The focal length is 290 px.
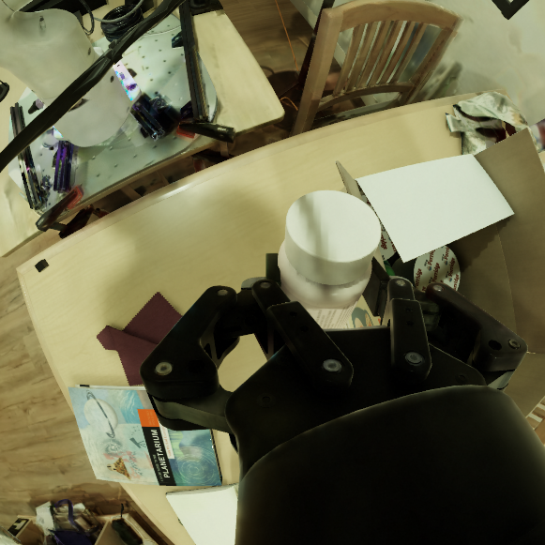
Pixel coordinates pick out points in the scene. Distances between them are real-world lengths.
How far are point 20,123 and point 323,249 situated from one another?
0.707 meters

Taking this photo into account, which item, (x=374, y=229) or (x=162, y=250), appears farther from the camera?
(x=162, y=250)

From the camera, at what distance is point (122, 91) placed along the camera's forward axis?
0.362 m

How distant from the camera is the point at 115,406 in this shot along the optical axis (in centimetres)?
38.8

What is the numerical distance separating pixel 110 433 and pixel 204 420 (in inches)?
18.16

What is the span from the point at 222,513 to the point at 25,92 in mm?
1029

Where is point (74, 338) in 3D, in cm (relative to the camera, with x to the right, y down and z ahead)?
(-34.1, 11.9, 40.9)

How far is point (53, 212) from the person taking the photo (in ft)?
1.328

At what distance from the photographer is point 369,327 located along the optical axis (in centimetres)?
10.1

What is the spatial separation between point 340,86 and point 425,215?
0.599m

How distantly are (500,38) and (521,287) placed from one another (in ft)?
2.700

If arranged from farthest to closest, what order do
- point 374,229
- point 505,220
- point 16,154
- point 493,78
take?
point 493,78 → point 505,220 → point 374,229 → point 16,154

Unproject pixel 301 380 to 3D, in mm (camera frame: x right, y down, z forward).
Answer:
(8, 31, 79)

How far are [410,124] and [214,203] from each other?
0.429 m

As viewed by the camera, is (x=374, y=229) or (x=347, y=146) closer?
(x=374, y=229)

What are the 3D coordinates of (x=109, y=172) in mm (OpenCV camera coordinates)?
(-299, -180, 445)

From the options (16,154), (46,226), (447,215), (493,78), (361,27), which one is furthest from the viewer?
(493,78)

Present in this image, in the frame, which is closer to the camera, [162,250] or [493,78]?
[162,250]

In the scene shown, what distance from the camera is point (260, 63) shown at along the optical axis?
123.9cm

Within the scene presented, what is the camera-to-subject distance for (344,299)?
136 mm

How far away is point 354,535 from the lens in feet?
0.083

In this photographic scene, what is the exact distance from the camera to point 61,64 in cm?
21.8

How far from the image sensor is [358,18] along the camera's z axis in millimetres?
416
